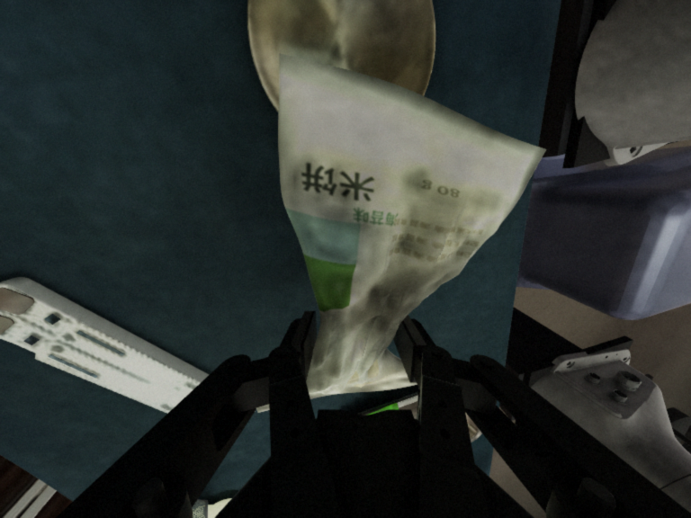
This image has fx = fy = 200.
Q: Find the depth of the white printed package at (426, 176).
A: about 8.3 cm
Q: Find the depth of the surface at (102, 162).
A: about 16.3 cm
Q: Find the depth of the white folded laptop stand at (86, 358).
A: about 20.2 cm
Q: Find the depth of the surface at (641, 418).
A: about 28.4 cm
